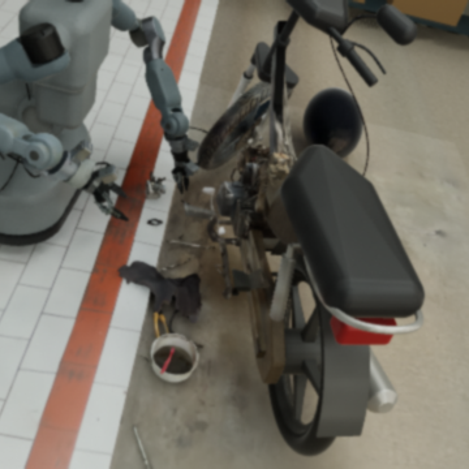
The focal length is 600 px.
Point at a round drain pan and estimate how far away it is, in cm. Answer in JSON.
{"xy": [185, 352], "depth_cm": 190.5}
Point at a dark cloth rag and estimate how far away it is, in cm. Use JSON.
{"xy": [153, 282], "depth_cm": 201.0}
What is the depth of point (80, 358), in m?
1.756
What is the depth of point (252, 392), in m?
1.855
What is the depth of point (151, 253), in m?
2.158
